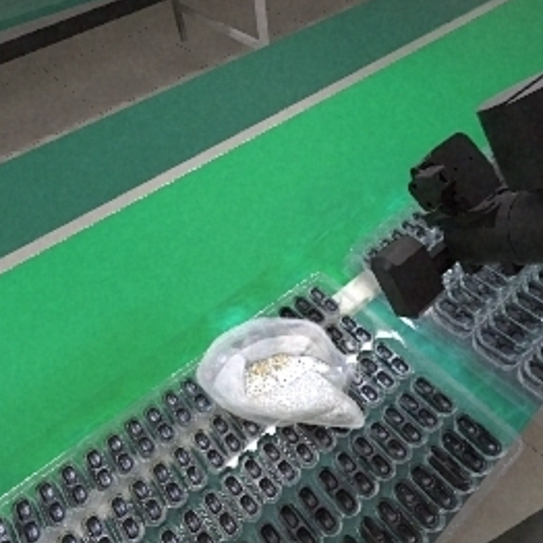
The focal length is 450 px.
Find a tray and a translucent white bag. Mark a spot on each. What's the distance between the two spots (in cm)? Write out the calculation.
Tray: pixel (502, 369), depth ≈ 62.2 cm
Translucent white bag: pixel (316, 390), depth ≈ 59.8 cm
Difference across the image ≈ 26.0 cm
Depth difference = 62.2 − 59.8 = 2.4 cm
Total distance = √(difference across the image² + depth difference²) = √(26.0² + 2.4²) = 26.1 cm
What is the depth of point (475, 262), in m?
0.38
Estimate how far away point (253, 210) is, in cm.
91.7
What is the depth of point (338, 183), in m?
0.95
